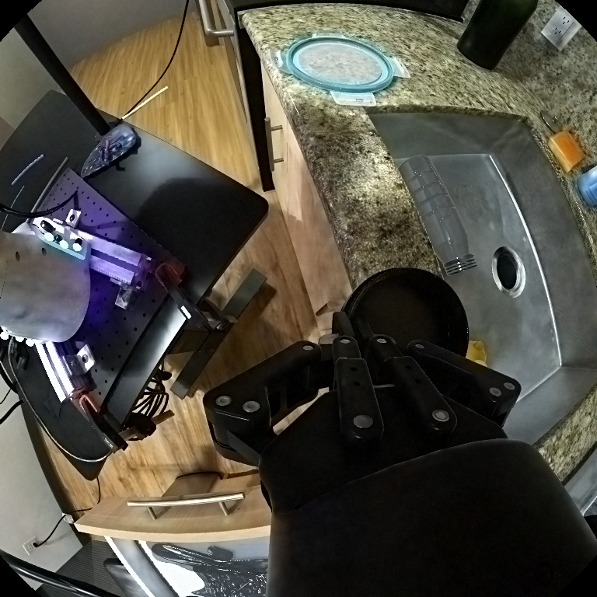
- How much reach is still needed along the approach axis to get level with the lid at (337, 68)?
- 0.229 metres
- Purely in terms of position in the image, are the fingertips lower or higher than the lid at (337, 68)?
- lower
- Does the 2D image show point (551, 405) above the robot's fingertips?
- no
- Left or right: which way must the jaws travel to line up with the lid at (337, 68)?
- right
